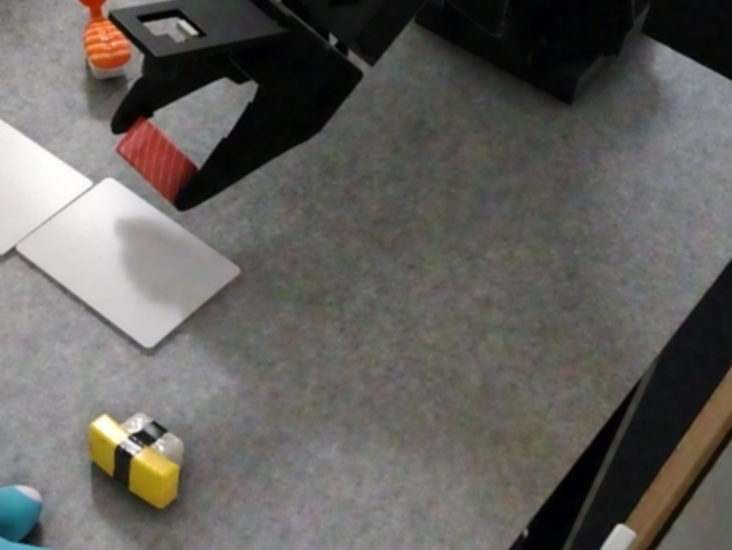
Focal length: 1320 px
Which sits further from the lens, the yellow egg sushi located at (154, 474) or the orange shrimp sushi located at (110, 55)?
The orange shrimp sushi
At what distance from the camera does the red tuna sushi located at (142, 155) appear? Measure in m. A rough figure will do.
0.60m
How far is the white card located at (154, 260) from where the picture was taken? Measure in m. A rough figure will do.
0.61m
